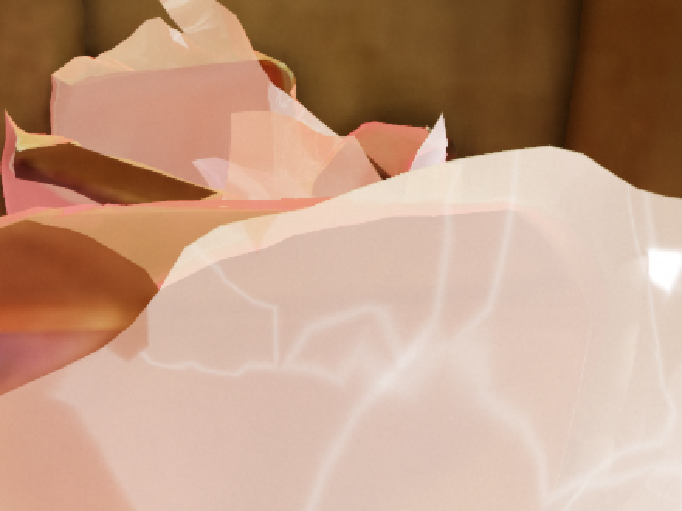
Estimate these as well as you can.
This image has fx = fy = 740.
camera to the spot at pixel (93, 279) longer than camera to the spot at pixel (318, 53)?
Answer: No.
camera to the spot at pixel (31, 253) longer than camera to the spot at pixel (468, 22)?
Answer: No.
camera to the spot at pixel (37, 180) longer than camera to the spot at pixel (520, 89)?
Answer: No.
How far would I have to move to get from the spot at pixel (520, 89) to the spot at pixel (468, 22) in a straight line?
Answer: Roughly 2.7 cm.
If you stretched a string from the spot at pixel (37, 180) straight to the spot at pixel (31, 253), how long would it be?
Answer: My estimate is 9.1 cm.
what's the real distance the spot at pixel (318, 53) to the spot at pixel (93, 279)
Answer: roughly 16.5 cm
